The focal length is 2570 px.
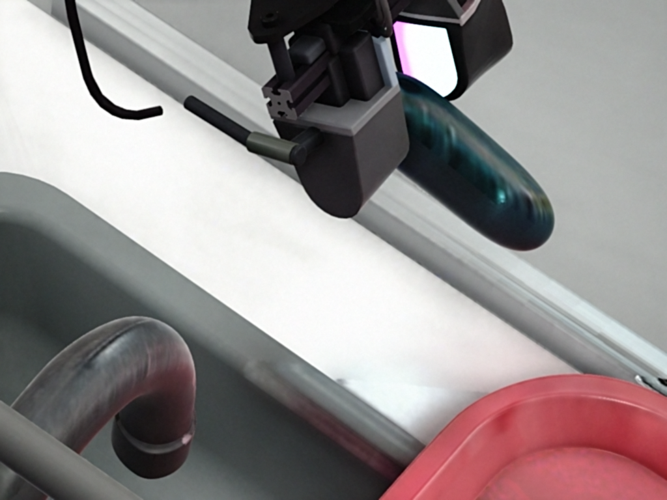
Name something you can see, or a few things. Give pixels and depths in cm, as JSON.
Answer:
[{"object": "dark teal capsule", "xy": [455, 150], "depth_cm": 75.4}]

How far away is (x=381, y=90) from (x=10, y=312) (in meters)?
0.20

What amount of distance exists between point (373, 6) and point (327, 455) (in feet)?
0.53

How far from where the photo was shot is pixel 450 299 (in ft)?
2.76

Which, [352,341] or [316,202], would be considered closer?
[316,202]

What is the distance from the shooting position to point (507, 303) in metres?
0.84

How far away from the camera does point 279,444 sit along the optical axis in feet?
2.68

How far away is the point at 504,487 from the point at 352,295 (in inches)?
3.48

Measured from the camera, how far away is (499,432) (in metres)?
0.79

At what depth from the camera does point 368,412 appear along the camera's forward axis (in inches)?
31.63

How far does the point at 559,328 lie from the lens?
2.714 feet

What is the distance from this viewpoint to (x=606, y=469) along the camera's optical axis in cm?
79.9

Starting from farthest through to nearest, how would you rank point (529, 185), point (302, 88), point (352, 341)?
point (352, 341) → point (529, 185) → point (302, 88)

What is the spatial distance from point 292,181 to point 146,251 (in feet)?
0.20

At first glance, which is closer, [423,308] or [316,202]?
[316,202]

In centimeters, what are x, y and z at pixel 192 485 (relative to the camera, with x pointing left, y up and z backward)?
(4.6, -7.8, -84.7)

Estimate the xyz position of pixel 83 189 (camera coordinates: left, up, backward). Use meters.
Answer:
(0.083, 0.020, -0.849)

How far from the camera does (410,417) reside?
0.81 metres
